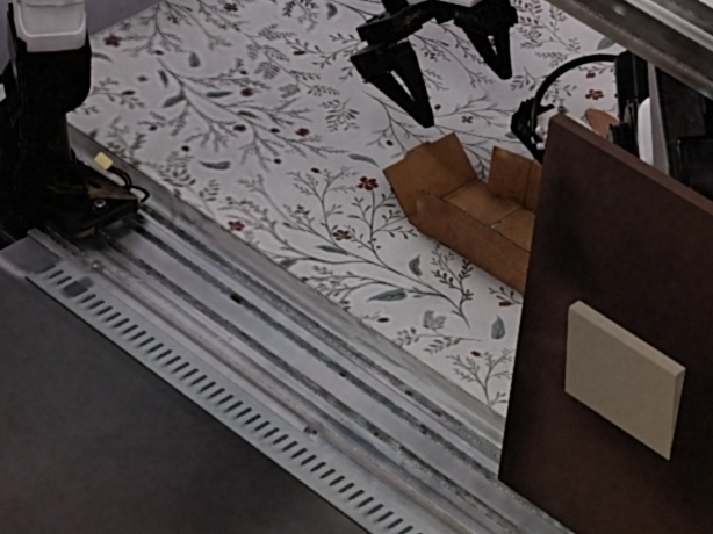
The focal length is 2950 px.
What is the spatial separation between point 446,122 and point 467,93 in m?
0.050

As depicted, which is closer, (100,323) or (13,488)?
(13,488)

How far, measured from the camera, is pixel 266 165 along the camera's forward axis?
263.1 centimetres

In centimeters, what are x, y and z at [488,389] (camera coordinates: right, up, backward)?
(10.7, -9.9, -238.8)

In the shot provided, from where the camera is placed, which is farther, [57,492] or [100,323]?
[100,323]

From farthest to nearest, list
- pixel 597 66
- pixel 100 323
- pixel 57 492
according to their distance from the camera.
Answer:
1. pixel 597 66
2. pixel 100 323
3. pixel 57 492

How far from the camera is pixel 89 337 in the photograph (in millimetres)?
2445

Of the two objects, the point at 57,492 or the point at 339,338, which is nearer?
the point at 57,492

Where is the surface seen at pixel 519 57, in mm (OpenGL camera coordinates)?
(153, 197, -2764)

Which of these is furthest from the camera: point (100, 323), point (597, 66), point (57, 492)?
point (597, 66)

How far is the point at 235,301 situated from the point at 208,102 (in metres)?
0.282

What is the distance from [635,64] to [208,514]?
1.566ft

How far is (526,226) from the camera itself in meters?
2.554

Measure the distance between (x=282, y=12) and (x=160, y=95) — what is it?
177 millimetres

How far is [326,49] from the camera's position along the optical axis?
277.6cm

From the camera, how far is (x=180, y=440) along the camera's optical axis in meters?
2.343

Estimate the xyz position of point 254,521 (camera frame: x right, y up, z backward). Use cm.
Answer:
(-7.8, -19.6, -226.9)

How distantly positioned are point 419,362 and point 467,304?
8.1 cm

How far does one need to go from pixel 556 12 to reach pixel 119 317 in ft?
1.988

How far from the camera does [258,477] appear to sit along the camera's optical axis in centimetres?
230.8

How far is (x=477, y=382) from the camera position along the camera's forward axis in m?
2.395

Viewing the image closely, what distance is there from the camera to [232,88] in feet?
8.943

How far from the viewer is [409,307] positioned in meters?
2.472
